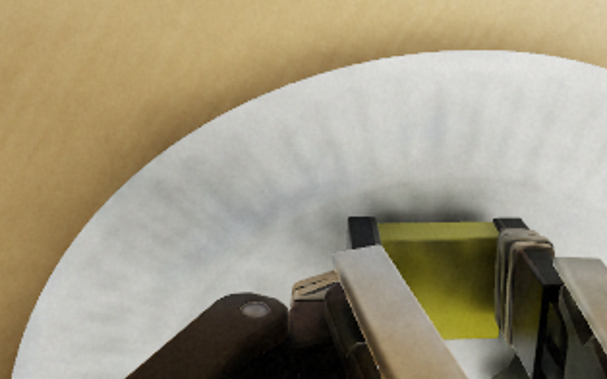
camera-nearest of the point at (594, 176) and the point at (416, 352):
The point at (416, 352)
the point at (588, 308) or the point at (584, 91) farther away:
The point at (584, 91)
Euclidean distance the point at (590, 263) to the point at (588, 308):
1.8 cm
